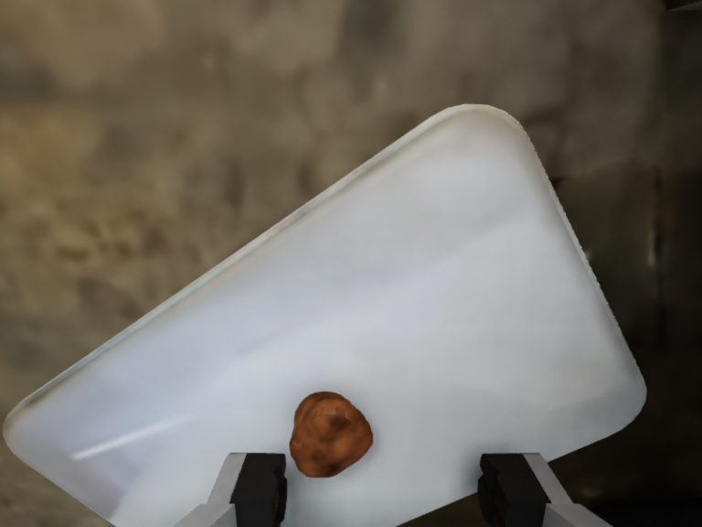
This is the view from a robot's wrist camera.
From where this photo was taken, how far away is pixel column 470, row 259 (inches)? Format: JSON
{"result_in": 4.1}

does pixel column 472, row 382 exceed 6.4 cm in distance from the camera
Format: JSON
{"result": true}

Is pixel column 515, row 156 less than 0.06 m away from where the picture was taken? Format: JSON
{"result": false}

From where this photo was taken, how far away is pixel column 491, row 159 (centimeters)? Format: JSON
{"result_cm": 9.3}

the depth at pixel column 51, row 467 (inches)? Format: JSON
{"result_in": 5.3}

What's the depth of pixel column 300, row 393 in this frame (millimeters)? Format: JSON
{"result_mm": 122}

